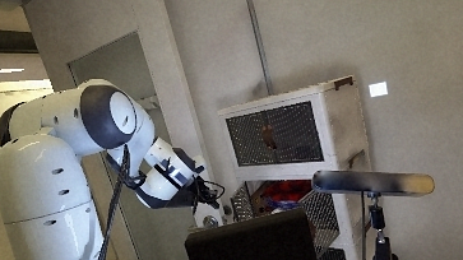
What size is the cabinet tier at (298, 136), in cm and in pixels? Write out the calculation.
Actual size ≈ 53.5 cm
Edges: (230, 156), (363, 118)
Size in pixels = √((363 − 230)² + (156 − 118)²) = 138 px
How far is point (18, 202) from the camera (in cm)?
38.7
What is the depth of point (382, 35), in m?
1.17
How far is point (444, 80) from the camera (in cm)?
112.6
